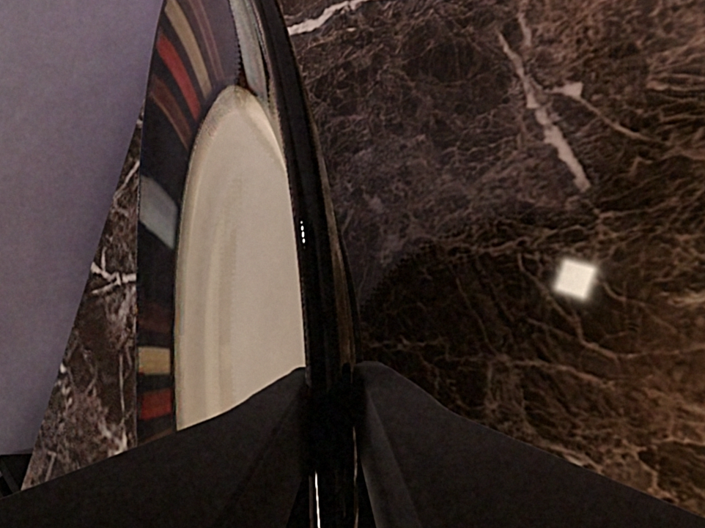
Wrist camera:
If I'm looking through this camera, how far away is the spot at (x=172, y=322)? Report lengths in m. Answer: It's roughly 0.242 metres from the lens.
Along the viewing direction, how far away is the spot at (x=362, y=241)? Report lengths in m. Answer: Roughly 0.283 metres.
Depth order question: does the spot at (x=278, y=131) come after the spot at (x=112, y=359) going away from the camera? (yes/no) Answer: No.
How far into the scene is the spot at (x=179, y=296), counting from the camera? Report lengths in m. Answer: I'd estimate 0.238 metres.
If I'm looking through this camera, how far away is the spot at (x=530, y=150)? Report lengths in m. Answer: Its depth is about 0.234 metres.
